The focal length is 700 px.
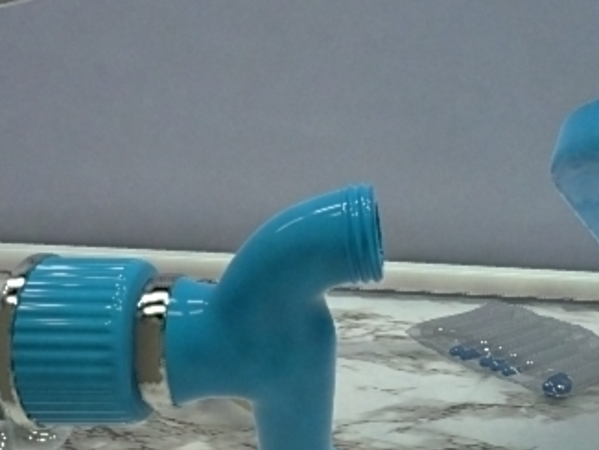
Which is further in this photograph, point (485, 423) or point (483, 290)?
point (483, 290)

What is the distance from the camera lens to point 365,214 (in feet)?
0.434

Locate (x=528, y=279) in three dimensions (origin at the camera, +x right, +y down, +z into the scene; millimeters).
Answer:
(197, 47, 577)

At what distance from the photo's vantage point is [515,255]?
2.001ft

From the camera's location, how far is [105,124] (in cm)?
64.8

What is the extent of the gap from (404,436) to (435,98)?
1.122 ft

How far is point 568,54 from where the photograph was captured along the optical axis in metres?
0.579

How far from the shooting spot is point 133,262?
0.157m

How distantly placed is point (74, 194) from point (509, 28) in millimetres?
407

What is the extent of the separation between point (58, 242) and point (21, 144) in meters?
0.090

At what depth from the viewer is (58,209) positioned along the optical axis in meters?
0.666

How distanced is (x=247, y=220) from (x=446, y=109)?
20.1 cm

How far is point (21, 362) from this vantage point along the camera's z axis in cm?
14.5

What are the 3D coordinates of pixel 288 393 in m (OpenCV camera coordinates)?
(-0.002, 0.037, 0.152)

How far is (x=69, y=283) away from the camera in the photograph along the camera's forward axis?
0.150 meters
